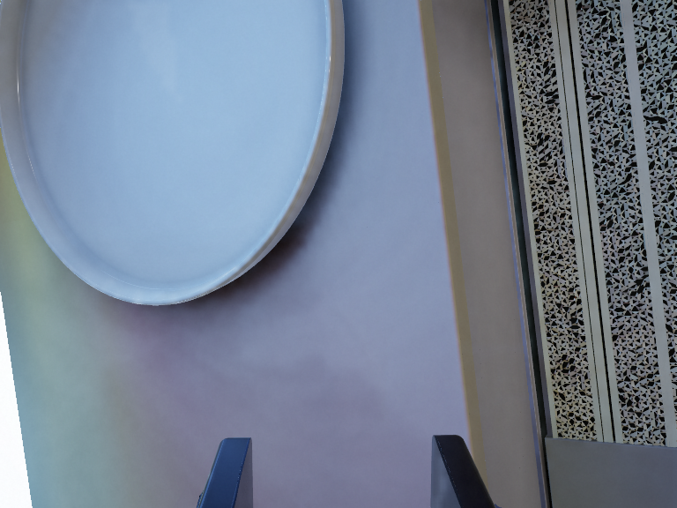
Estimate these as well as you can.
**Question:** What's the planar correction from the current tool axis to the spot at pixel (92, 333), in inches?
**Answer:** left by 6.6; down by 1.5

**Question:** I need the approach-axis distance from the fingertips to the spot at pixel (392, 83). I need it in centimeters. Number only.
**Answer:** 14.4

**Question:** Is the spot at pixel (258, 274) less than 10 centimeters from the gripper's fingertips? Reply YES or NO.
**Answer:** NO

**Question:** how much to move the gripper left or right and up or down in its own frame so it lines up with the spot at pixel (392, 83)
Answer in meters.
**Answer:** right by 0.023; up by 0.110

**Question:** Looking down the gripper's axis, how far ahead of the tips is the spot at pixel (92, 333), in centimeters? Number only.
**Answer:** 25.6

